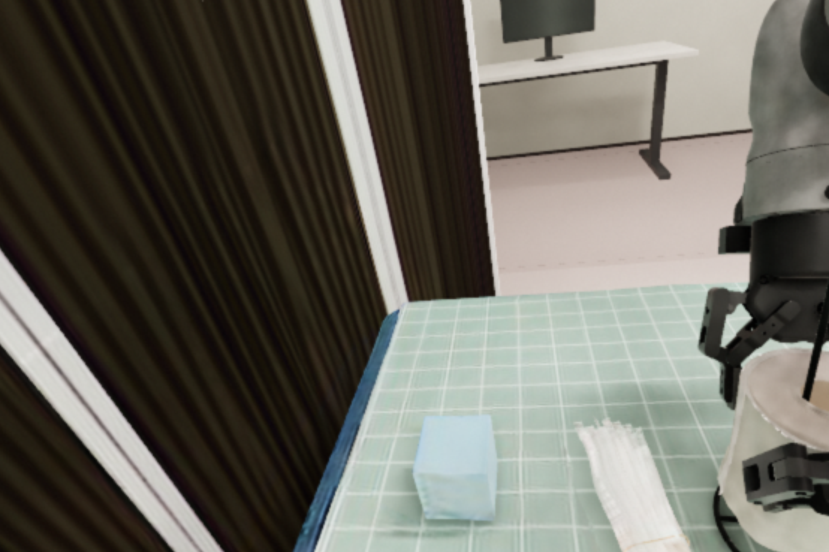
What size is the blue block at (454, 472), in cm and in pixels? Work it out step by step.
True size ≈ 9.5 cm
Edge pixels: (454, 416), (454, 518)
Apparent size = 518 − 416 = 102 px
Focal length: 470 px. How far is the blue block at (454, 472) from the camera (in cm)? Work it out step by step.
Depth = focal length × true size / apparent size = 470 × 9.5 / 102 = 43.8 cm
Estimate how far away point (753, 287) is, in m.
0.390
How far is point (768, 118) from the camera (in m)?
0.369
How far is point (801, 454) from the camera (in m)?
0.250
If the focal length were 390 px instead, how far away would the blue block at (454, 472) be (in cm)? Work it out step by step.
Depth = focal length × true size / apparent size = 390 × 9.5 / 102 = 36.3 cm
